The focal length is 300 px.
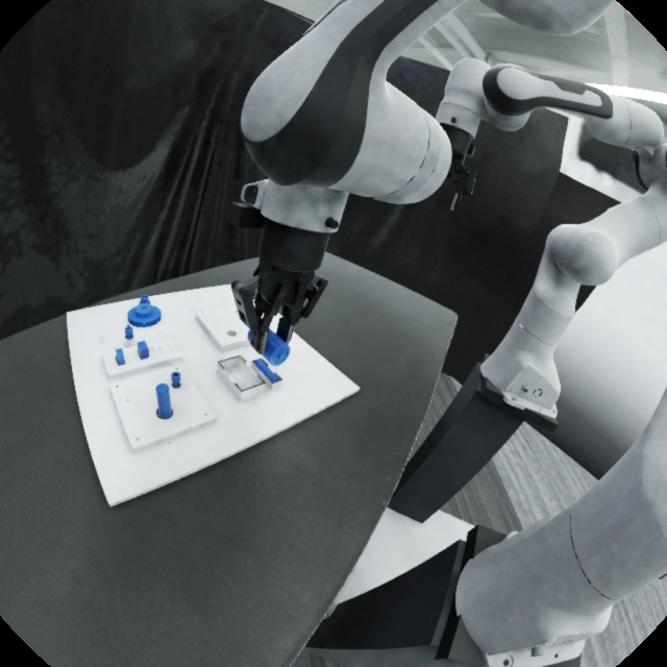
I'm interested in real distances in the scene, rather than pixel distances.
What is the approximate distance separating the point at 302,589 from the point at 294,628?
1.64 inches

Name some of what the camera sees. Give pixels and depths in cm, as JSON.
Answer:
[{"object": "large blue cylinder", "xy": [274, 350], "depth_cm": 37.6}, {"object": "large blue gear", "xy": [141, 317], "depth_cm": 43.8}]

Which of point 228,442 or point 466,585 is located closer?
point 466,585

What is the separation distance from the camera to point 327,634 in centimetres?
42.2

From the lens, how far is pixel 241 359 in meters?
0.42

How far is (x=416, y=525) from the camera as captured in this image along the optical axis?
79.3 centimetres

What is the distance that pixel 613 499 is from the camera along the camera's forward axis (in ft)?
0.39

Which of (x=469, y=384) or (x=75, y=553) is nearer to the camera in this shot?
(x=75, y=553)

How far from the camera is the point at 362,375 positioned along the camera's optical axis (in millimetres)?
515

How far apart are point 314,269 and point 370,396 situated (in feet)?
0.79

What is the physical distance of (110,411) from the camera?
0.29 metres

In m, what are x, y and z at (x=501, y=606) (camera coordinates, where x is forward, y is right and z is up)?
(0.155, 0.147, -0.238)

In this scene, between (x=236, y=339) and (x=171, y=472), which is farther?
(x=236, y=339)

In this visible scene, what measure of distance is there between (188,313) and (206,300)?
6.4 centimetres

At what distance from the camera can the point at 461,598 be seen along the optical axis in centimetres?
19.5

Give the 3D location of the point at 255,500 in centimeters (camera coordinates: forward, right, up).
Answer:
(27.3, -8.1, -17.4)

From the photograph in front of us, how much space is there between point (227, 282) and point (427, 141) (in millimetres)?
583

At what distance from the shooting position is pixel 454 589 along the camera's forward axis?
0.734 ft
